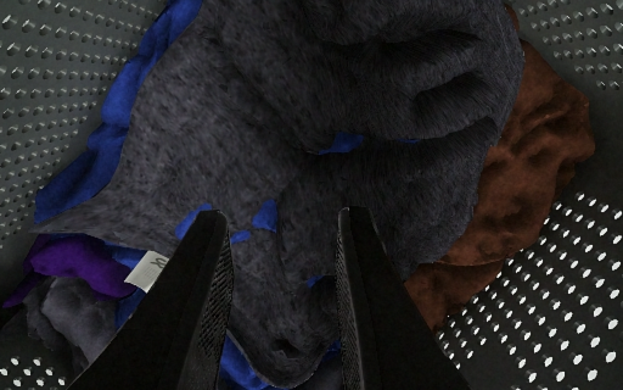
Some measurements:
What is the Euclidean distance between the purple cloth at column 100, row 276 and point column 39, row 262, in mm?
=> 33 mm.
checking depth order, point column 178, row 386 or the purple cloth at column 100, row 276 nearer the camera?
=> Point column 178, row 386.
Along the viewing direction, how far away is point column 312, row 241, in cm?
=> 24.4 cm.
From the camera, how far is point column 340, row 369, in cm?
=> 27.7 cm.
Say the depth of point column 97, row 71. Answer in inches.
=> 9.2 in.
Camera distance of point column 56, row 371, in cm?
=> 30.3 cm.
